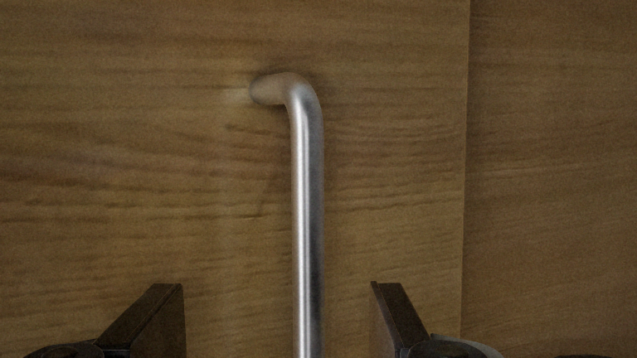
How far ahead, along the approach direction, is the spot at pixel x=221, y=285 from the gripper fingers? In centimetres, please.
2.5 cm
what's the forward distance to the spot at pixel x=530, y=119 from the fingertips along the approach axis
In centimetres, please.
13.8 cm
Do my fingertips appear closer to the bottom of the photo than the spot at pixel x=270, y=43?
Yes
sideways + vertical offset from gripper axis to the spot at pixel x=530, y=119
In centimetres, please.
Right 10.9 cm and up 4.7 cm
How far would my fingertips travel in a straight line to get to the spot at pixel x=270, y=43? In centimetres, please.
7.5 cm
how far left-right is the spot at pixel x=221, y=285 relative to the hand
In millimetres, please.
Left 18 mm
